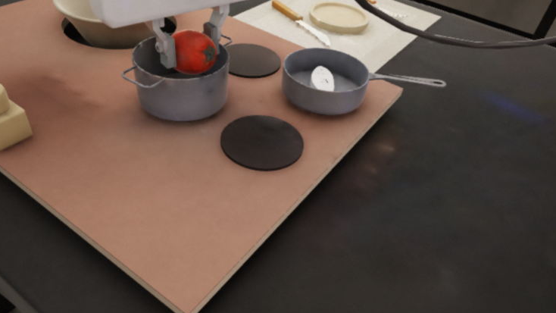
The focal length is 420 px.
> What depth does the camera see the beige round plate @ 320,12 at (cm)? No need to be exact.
The camera is 90 cm from the beige round plate @ 320,12.
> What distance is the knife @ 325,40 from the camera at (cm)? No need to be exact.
I'd estimate 81 cm.
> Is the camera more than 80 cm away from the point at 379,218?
no
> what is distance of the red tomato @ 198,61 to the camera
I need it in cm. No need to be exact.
Roughly 49 cm from the viewpoint.
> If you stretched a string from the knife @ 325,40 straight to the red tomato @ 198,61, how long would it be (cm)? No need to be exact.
Just about 39 cm.
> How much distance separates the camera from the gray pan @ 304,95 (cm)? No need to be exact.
54 cm from the camera.
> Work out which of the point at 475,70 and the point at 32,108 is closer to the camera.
The point at 32,108 is closer.
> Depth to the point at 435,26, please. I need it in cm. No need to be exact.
Looks like 94 cm.
